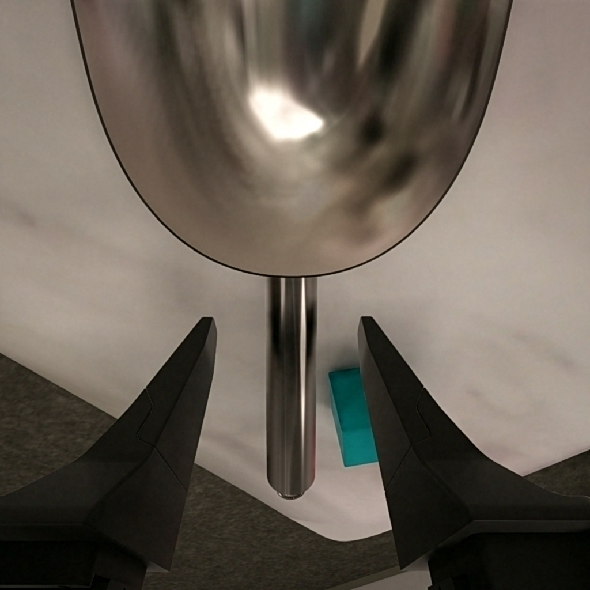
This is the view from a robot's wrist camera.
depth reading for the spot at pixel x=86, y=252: 16.0 cm
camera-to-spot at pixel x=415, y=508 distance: 8.8 cm
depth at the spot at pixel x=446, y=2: 9.8 cm
